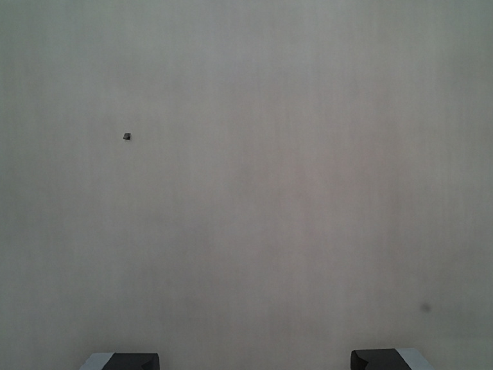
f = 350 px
left-right and up-down from the gripper axis to the spot at column 318, row 246 (cm)	right by 1.8, up by 2.9
left-right and up-down from the gripper axis to the spot at column 91, row 298 (cm)	left by 4.6, up by 1.4
the spot at column 443, row 345 horizontal offset from tool tip (cm)	right by 5.5
the spot at column 91, row 298 camera range (cm)	9.9
